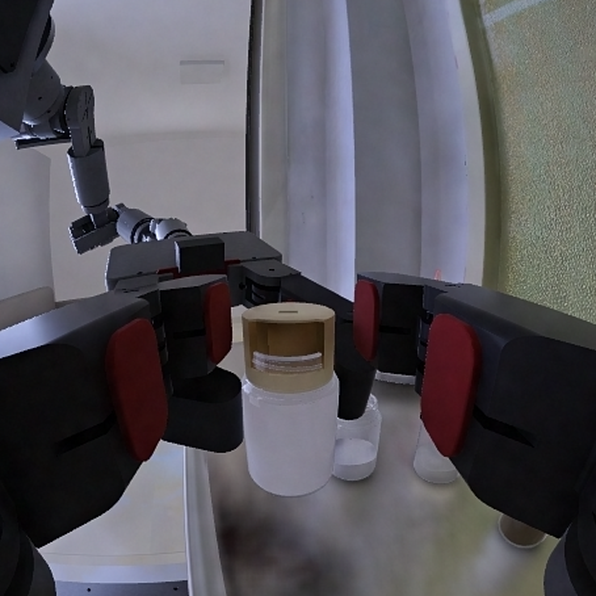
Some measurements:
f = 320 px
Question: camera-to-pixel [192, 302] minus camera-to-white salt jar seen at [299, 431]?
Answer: -23 millimeters

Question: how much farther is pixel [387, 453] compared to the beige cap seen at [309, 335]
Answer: 169 millimeters

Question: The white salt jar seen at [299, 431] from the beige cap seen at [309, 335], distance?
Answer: 47 millimeters

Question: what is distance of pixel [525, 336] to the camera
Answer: 48 millimeters

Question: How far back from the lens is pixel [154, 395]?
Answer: 78 millimeters

